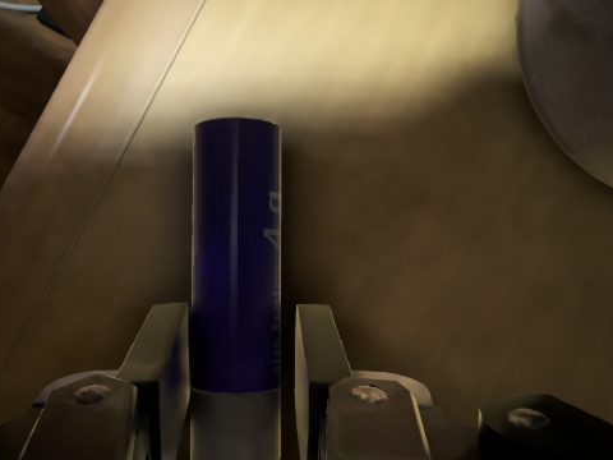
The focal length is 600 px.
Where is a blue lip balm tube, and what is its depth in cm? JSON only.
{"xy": [234, 214], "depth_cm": 11.3}
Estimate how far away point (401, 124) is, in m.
0.133
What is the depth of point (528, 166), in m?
0.132
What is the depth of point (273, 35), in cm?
13.4
